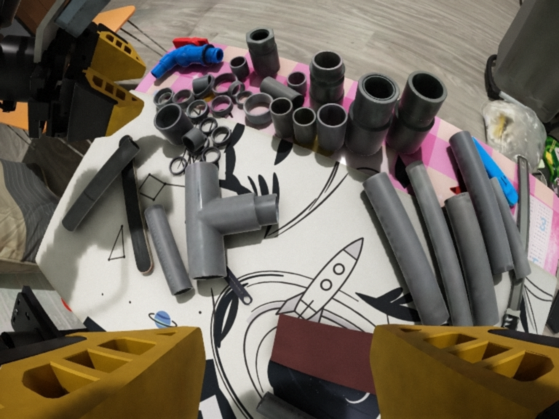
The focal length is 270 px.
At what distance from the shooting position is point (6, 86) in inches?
4.47

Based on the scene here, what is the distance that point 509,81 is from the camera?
49.0 cm

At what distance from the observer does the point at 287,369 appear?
21.0 centimetres

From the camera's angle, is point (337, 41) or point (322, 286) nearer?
point (322, 286)

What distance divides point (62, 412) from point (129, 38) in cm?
131.5

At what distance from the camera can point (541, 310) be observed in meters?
0.181

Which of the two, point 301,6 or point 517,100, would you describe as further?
point 301,6

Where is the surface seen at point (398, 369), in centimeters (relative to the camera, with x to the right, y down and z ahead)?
(2.8, 3.8, 5.2)

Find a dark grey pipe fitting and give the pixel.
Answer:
[375,116]

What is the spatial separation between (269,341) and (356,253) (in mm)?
110

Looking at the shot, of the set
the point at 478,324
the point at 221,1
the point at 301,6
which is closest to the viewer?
the point at 478,324

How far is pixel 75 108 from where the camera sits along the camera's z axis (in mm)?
146

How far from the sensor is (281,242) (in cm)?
24.2

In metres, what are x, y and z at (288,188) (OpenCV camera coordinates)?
(0.009, -0.020, 0.255)

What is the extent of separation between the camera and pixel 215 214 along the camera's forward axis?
0.724ft

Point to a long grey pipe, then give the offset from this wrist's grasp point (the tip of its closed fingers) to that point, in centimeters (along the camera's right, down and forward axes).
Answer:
(456, 288), offset (14.9, 2.9, 11.8)

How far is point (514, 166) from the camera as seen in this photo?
230 mm

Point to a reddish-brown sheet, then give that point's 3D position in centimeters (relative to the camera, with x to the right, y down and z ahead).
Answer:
[308,344], at (2.5, 11.5, 20.9)

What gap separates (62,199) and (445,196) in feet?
1.567

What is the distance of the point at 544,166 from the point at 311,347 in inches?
31.62
